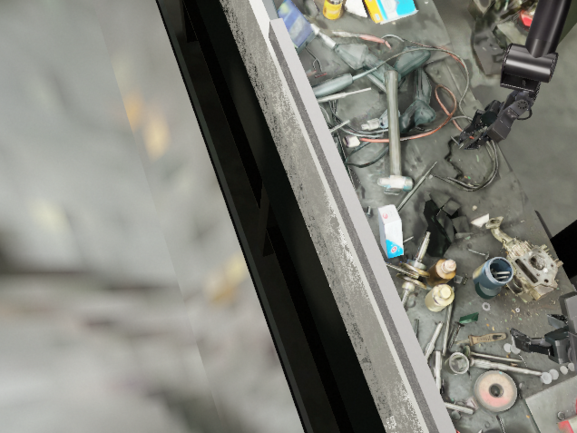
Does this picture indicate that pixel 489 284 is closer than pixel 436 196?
Yes

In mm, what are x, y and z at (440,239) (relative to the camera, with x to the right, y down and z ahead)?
(412, 61, 1694)

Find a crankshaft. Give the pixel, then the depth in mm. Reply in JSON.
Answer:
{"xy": [412, 273], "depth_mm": 1598}

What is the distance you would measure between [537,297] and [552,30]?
662 mm

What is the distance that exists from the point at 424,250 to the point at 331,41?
69.0cm

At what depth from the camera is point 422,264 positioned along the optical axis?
5.272 feet

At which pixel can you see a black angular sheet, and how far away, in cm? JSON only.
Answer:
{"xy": [441, 218], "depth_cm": 168.3}

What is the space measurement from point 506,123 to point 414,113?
0.271 metres

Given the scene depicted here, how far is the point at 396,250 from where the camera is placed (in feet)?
5.390

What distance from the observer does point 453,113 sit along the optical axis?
1.830 m

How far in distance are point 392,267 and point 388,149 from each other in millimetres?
366

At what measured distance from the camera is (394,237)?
1.604m

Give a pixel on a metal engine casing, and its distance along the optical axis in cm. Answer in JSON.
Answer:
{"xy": [540, 270], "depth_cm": 161.3}

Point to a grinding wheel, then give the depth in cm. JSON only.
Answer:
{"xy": [490, 380], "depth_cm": 155.7}

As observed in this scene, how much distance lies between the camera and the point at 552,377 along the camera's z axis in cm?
158.5

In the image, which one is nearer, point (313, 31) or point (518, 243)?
point (518, 243)

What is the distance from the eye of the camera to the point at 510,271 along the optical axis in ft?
5.244

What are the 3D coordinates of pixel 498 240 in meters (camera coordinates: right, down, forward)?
(0.576, 0.064, 1.709)

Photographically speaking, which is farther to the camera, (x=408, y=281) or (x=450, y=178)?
(x=450, y=178)

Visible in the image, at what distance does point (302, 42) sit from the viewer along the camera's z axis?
182.5 centimetres

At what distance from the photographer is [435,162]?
1782 millimetres
